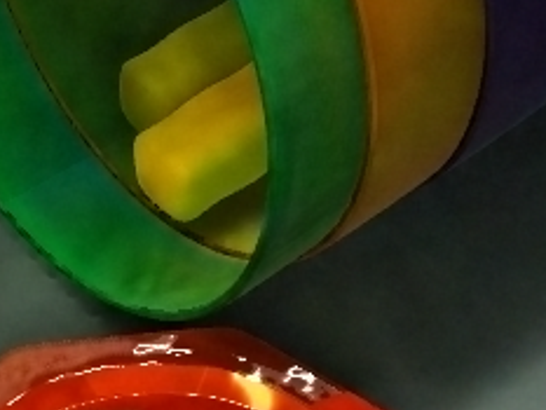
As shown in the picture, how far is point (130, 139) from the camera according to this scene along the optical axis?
1.874 ft

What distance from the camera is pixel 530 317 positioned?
1.822ft

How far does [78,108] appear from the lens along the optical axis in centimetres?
57.2

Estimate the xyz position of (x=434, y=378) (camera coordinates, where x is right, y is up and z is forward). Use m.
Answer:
(0.020, -0.021, 0.550)

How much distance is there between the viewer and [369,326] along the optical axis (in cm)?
55.5

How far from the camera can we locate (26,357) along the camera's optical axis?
1.745ft

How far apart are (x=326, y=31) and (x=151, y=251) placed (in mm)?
60

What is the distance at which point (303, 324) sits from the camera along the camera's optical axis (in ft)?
1.820

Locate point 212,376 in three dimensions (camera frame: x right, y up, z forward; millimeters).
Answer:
(-7, -20, 531)

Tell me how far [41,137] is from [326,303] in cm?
4.4

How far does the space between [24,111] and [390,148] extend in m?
0.066

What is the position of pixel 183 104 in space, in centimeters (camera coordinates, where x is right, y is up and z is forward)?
(-1.1, 1.3, 55.8)

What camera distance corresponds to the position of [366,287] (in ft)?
1.832

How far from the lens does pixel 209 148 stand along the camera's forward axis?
1.808 ft

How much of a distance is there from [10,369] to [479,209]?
70 millimetres

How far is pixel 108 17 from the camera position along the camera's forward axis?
1.892ft

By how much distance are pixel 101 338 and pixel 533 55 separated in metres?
0.062
